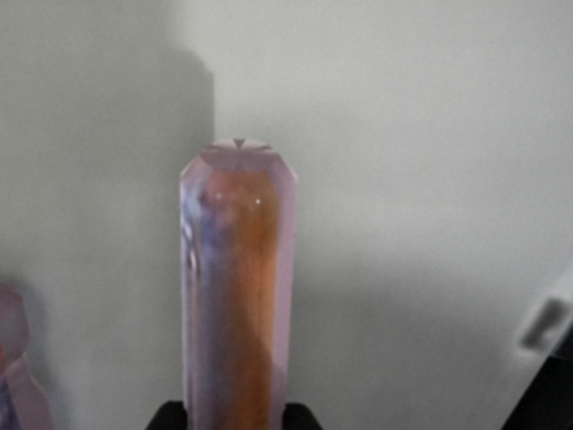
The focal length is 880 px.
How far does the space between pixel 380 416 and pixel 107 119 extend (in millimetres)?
59

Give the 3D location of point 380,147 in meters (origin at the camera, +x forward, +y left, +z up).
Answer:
(0.108, -0.011, 0.008)

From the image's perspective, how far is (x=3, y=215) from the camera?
11.0cm

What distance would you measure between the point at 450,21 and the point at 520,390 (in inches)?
2.20

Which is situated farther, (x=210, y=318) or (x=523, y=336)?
(x=523, y=336)

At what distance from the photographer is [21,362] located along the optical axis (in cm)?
11.6

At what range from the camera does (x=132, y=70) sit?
0.101 m

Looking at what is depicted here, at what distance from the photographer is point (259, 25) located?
99mm

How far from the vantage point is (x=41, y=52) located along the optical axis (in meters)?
0.099

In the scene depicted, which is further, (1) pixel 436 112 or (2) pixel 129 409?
(2) pixel 129 409

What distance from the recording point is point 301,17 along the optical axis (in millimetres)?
99

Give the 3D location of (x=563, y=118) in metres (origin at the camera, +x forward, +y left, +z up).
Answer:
(0.107, -0.033, 0.012)

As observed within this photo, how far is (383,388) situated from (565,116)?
4.6 cm

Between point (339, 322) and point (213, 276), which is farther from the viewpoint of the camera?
point (339, 322)

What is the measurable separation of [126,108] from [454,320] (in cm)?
5.3

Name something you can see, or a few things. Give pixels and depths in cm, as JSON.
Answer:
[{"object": "purple clear handled screwdriver", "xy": [0, 322], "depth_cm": 10.9}, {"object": "small purple screwdriver", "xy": [247, 247], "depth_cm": 8.7}]

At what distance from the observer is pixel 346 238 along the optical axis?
114 millimetres

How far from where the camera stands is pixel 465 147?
0.355 feet
